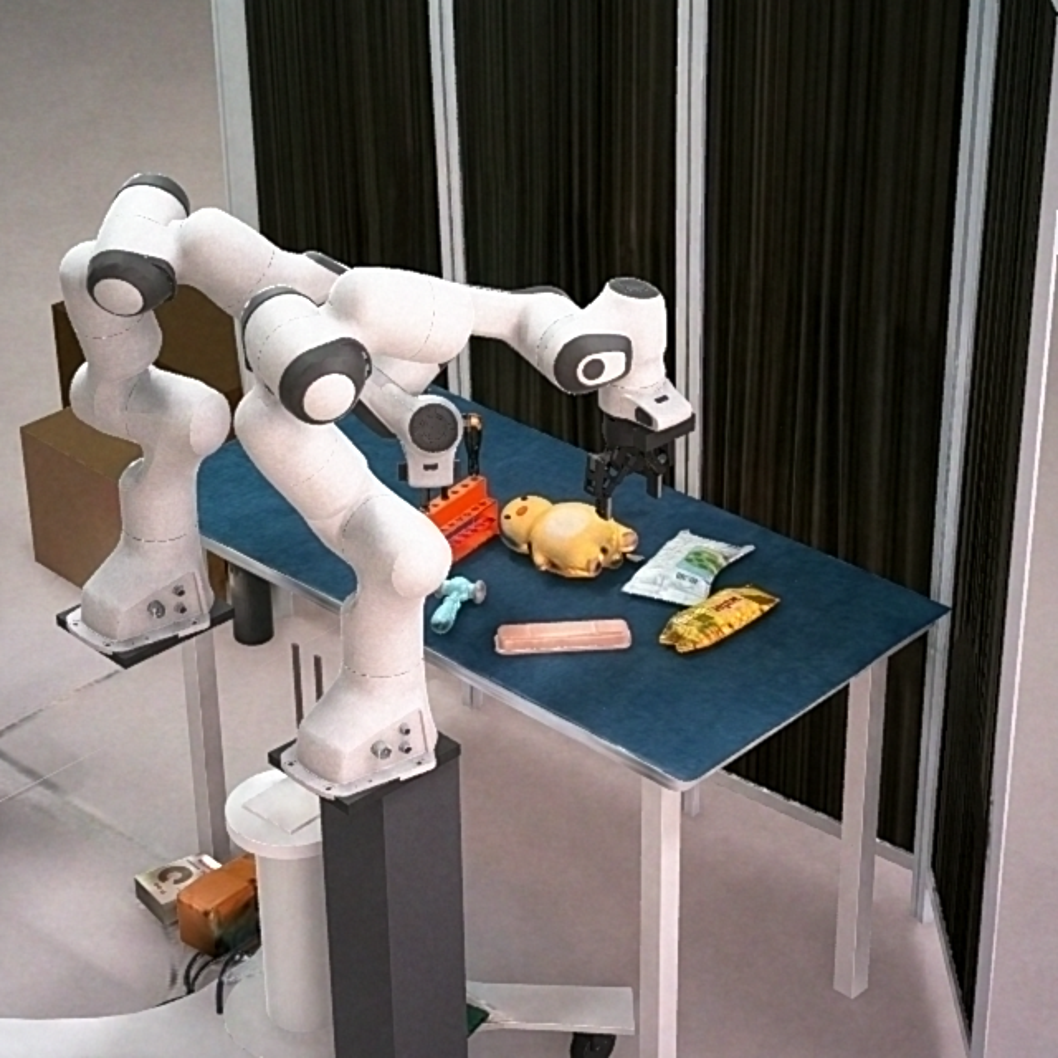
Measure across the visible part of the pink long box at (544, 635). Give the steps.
Physical span ≈ 19.0 cm
Edges: (497, 638), (627, 631)
Apparent span = √((627 - 497)² + (638 - 631)²) = 130 px
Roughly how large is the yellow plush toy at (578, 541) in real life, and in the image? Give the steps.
Physical span ≈ 19.5 cm
Edges: (499, 521), (622, 552)
Apparent span = √((622 - 499)² + (552 - 521)²) = 127 px
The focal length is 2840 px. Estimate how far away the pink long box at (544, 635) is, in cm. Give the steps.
Distance from the camera = focal length · physical span / apparent span = 2840 · 19.0 / 130 = 415.1 cm
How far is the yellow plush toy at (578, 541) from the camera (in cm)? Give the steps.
Distance from the camera = focal length · physical span / apparent span = 2840 · 19.5 / 127 = 436.1 cm
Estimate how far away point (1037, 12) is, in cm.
364.3
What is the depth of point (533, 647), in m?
4.13
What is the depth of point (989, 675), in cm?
408.3
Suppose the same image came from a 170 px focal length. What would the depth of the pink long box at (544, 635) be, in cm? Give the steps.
Distance from the camera = focal length · physical span / apparent span = 170 · 19.0 / 130 = 24.8 cm
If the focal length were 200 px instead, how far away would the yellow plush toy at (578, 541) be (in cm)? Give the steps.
Distance from the camera = focal length · physical span / apparent span = 200 · 19.5 / 127 = 30.7 cm
